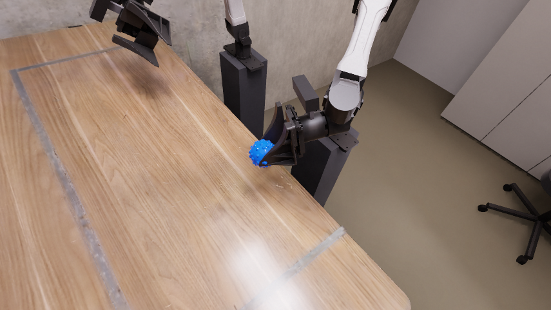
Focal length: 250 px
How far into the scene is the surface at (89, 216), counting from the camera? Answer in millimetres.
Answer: about 595 mm
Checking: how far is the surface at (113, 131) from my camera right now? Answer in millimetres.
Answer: about 762 mm
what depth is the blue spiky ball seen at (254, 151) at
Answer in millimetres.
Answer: about 540 mm
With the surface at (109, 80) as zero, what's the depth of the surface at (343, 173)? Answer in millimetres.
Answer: about 918 mm
